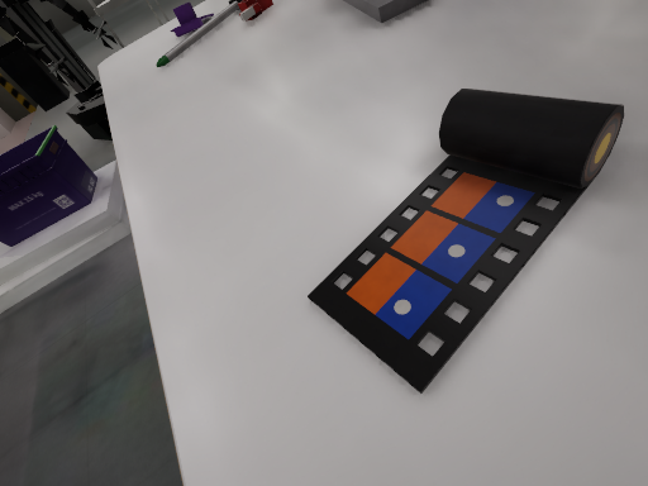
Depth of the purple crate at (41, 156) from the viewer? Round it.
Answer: 161 centimetres.
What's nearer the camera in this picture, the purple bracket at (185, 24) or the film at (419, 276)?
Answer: The film.
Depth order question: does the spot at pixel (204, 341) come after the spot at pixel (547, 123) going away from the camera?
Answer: Yes.
